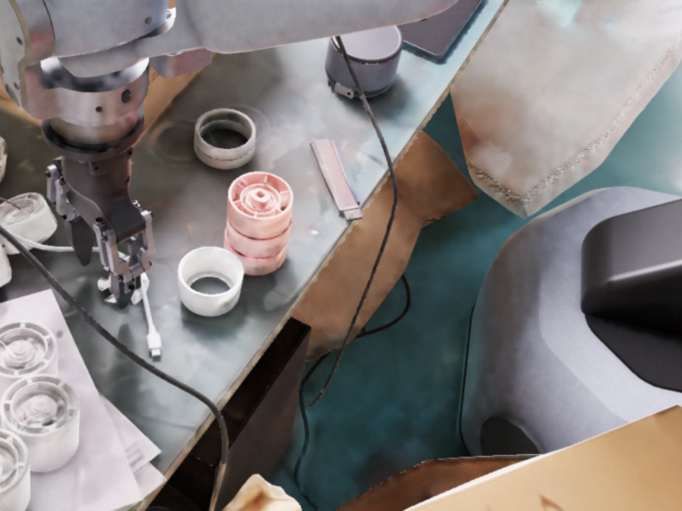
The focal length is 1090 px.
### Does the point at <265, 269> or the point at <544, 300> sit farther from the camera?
the point at <544, 300>

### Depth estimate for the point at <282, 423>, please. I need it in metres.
1.47 m

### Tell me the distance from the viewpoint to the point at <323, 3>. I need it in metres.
0.61 m

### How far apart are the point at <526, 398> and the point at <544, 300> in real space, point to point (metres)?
0.13 m

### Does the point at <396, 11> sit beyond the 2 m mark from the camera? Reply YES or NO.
NO

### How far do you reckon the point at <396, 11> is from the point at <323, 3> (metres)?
0.04 m

